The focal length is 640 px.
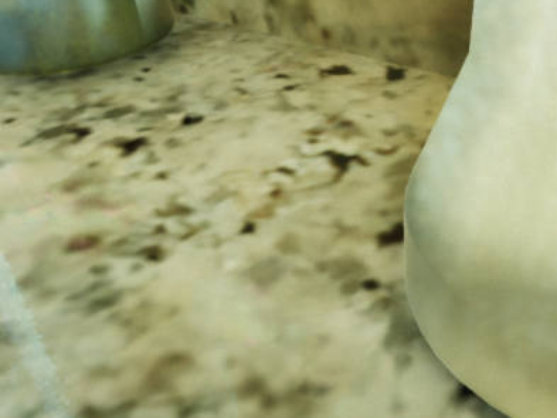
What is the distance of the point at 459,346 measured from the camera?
8.7cm

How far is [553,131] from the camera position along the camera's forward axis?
0.070 metres

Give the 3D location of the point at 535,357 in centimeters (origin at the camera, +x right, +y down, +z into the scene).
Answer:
(3.1, 1.8, 7.5)

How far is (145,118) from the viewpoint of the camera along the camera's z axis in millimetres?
182

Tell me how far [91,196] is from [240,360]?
6.5 cm

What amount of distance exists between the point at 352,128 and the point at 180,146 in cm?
4.4

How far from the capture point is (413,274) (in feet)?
0.318

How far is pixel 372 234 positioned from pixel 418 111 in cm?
5.6

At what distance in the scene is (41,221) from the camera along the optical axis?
144mm

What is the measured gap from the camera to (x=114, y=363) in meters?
0.106

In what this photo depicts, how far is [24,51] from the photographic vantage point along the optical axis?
21.0 centimetres

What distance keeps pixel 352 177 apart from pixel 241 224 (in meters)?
0.028

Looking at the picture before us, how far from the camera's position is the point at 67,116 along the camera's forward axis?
0.188m

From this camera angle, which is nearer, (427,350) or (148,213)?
(427,350)

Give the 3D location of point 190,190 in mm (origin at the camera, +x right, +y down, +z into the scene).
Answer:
(-19, -4, 148)

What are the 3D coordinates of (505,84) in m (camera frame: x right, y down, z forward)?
(0.027, -0.015, 0.075)

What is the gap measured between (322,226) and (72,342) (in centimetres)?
5.0

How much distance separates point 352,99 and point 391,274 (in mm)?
76

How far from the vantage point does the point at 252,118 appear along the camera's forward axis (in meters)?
0.175
